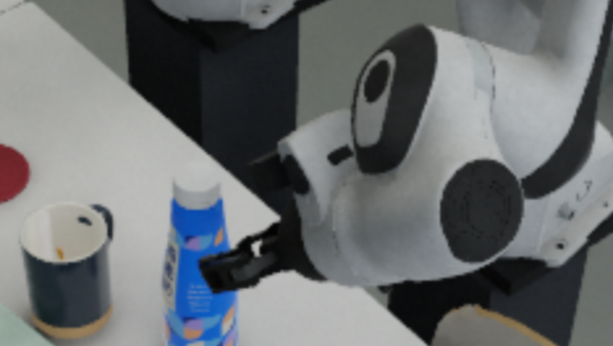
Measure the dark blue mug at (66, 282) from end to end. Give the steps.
Physical span ≈ 12.4 cm
Opposite edges: (66, 201), (66, 337)
Apparent span = 337 − 201 = 136 px
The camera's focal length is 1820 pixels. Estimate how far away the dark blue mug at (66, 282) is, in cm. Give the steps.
Distance = focal length × physical span / apparent span = 1820 × 12.4 / 136 = 165.9 cm
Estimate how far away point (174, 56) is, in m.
2.016
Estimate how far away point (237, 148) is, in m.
2.116
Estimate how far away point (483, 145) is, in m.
1.248
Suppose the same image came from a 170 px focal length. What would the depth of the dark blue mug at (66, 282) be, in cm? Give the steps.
Distance = focal length × physical span / apparent span = 170 × 12.4 / 136 = 15.5 cm
